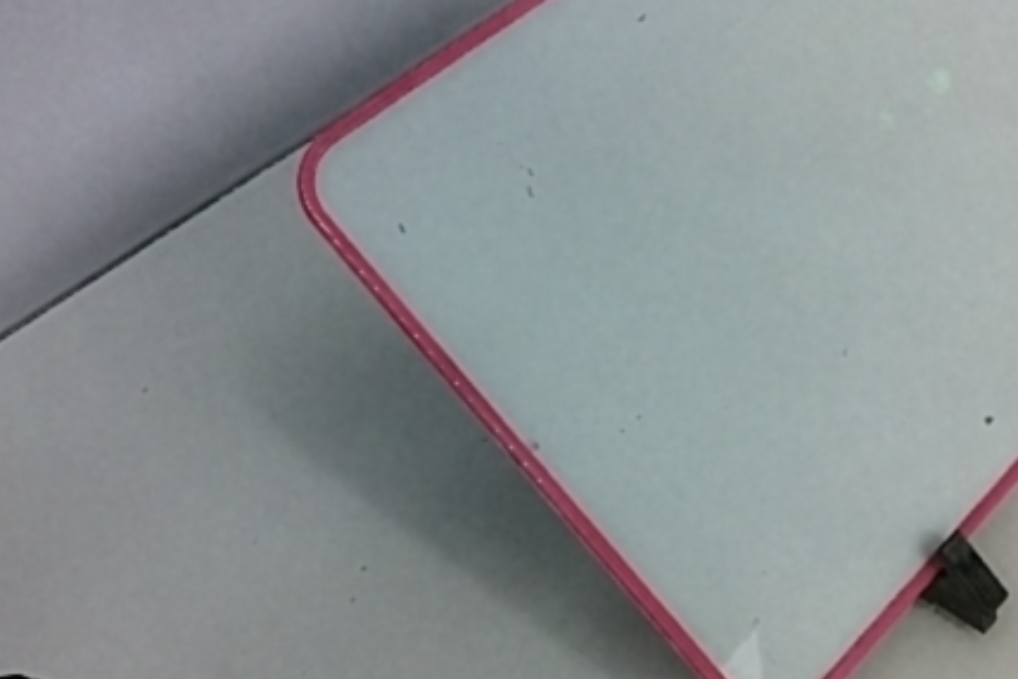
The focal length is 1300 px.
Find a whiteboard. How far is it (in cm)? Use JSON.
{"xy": [789, 110], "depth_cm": 55.3}
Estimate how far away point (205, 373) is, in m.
0.703
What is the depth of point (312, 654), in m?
0.562
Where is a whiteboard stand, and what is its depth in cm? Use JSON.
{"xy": [976, 589], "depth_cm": 49.9}
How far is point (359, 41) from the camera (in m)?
0.882
